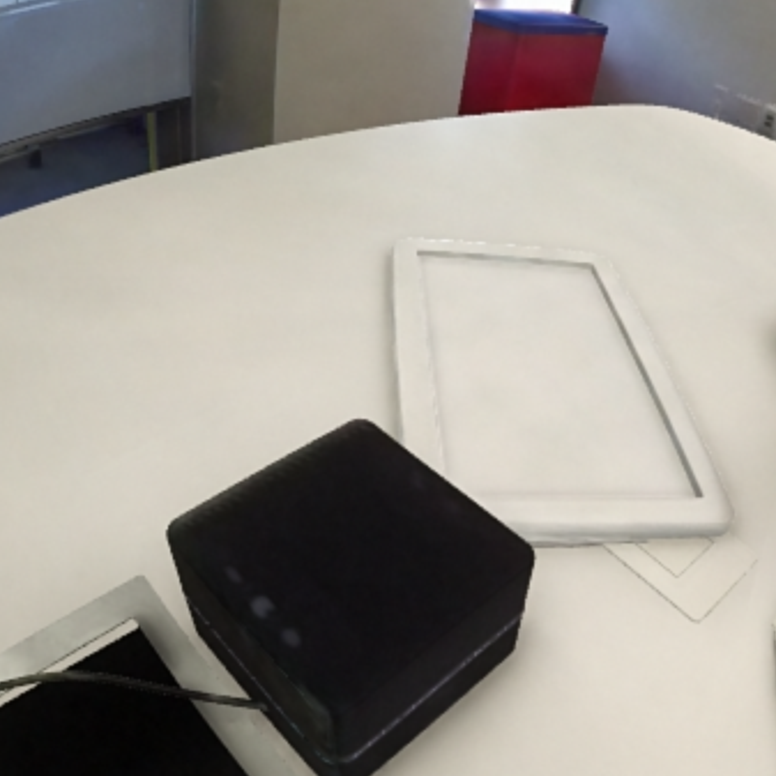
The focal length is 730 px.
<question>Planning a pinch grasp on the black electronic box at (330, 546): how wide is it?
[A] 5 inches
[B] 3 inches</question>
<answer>A</answer>
